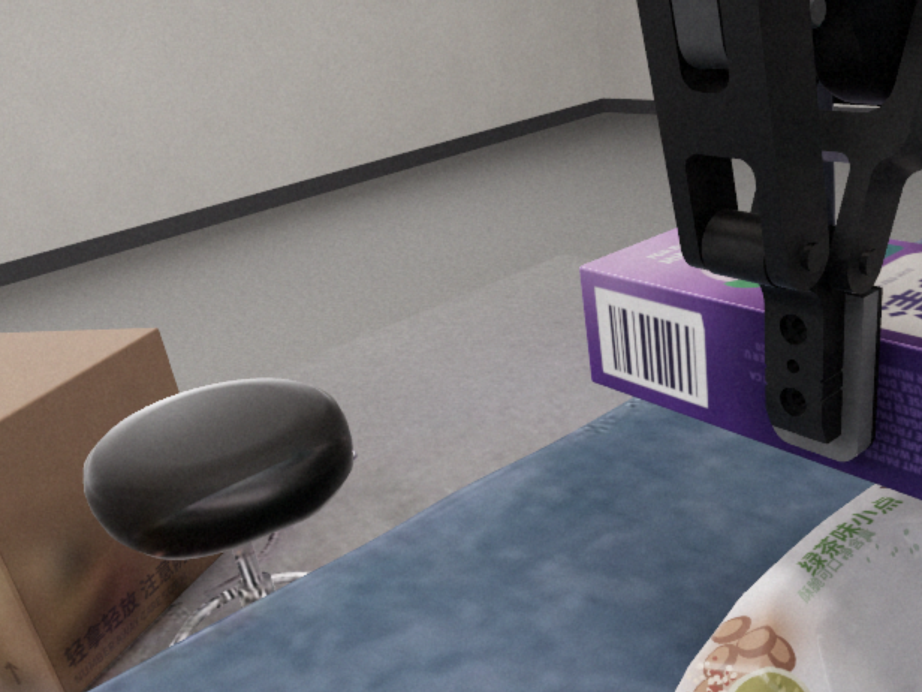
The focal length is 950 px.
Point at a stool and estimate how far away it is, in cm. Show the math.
Location: (222, 454)
Opposite edges: (123, 545), (348, 426)
Size in the image = sqrt((348 - 123)**2 + (545 - 426)**2) = 255 px
Physical size ~ 28.8 cm
Depth = focal length * physical size / size in the image = 950 * 28.8 / 255 = 107.3 cm
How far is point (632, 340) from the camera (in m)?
0.245
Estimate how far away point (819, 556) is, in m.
0.240
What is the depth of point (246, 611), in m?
0.333
